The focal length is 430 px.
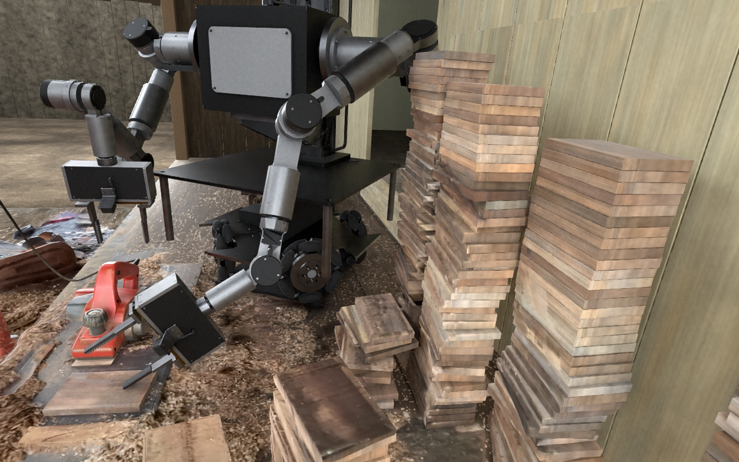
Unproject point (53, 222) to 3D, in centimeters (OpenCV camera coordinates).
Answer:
(-158.2, -4.5, 214.7)

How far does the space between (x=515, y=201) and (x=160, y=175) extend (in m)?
0.85

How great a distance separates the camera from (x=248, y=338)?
978mm

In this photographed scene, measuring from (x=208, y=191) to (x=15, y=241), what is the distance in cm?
83.4

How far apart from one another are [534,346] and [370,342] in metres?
0.28

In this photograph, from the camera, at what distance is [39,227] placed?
6.822ft

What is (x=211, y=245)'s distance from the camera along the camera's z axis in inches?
58.36

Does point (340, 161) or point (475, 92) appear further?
point (340, 161)

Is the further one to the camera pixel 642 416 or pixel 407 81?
pixel 407 81

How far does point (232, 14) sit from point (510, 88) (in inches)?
26.47

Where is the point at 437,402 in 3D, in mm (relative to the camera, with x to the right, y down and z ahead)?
(119, 298, 747)

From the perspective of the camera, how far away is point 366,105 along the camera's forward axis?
2112 mm

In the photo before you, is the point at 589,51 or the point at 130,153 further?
the point at 130,153

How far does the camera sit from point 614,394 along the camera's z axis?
0.56m

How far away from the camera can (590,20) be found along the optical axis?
686mm

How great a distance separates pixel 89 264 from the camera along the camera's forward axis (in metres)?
1.29

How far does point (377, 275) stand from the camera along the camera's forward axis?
134.0 centimetres
